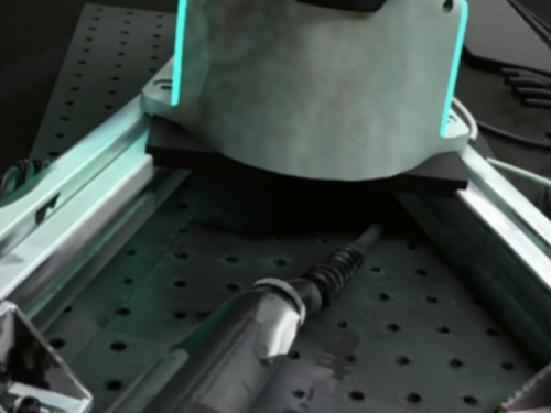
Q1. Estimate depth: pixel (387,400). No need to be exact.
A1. I'd estimate 38 cm.

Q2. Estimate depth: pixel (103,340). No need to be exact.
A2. I'd estimate 39 cm.

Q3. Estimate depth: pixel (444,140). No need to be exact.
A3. I'd estimate 50 cm.

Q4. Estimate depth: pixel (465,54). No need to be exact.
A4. I'd estimate 83 cm.

